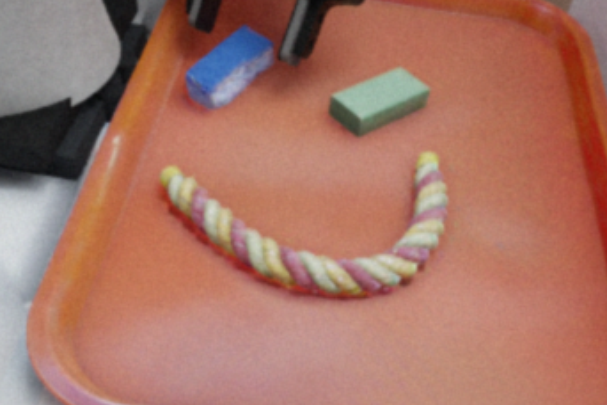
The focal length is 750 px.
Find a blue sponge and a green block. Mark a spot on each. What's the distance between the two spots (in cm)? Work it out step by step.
Blue sponge: at (226, 59), depth: about 47.1 cm
Green block: at (384, 98), depth: about 46.3 cm
Difference in the image plane: about 10.2 cm
Depth difference = 47.1 - 46.3 = 0.8 cm
Straight-line distance = sqrt(difference in the image plane^2 + depth difference^2) = sqrt(10.2^2 + 0.8^2) = 10.2 cm
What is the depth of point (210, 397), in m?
0.332
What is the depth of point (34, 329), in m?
0.326
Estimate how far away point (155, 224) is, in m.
0.394
